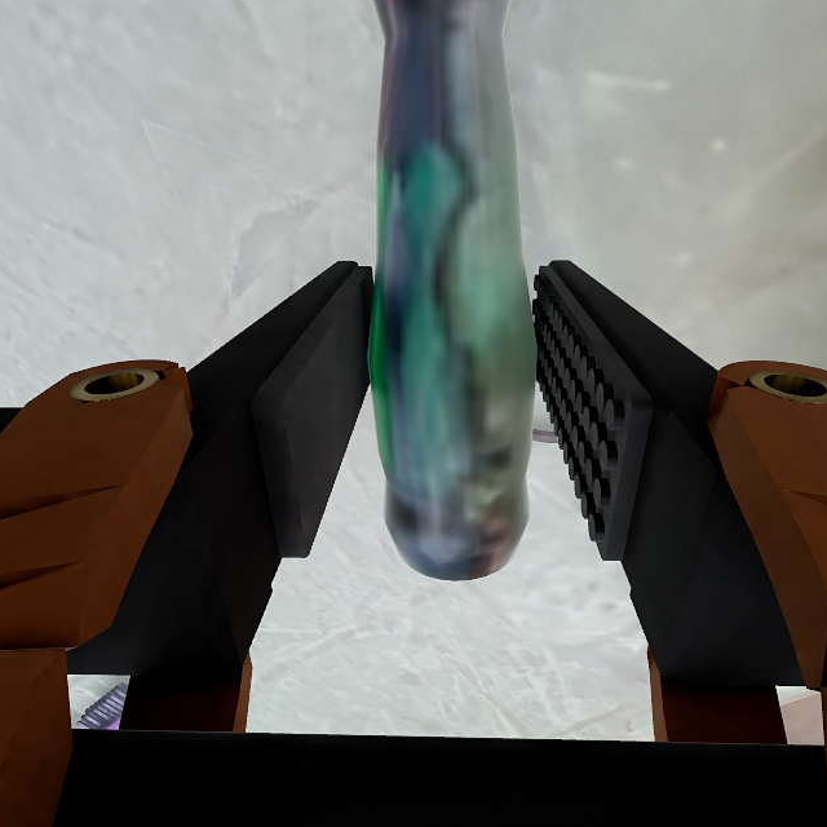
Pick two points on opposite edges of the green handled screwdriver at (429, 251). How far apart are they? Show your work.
Actual size ≈ 2.5 cm
Opposite edges: (376, 253), (523, 250)
Size in pixels = sqrt((523 - 376)^2 + (253 - 250)^2) = 147 px
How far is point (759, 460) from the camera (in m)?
0.030
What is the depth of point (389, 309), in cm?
8.9
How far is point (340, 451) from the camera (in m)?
0.077
